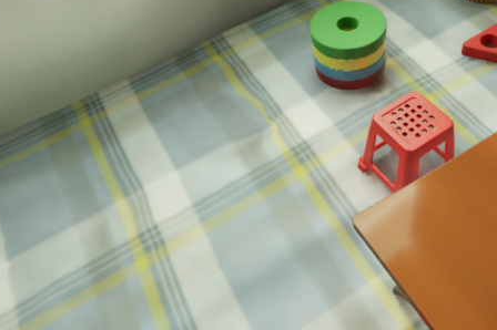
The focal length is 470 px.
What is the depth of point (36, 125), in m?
0.288
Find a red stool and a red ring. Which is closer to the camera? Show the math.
Red stool: pixel (408, 168), depth ≈ 21.1 cm
Red ring: pixel (354, 84), depth ≈ 28.2 cm
Comparison: 21.1 < 28.2
Answer: red stool
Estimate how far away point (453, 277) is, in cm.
13.6
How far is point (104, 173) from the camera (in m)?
0.260
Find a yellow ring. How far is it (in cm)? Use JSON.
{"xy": [347, 65], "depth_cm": 26.9}
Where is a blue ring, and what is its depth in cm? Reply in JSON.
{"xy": [353, 75], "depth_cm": 27.6}
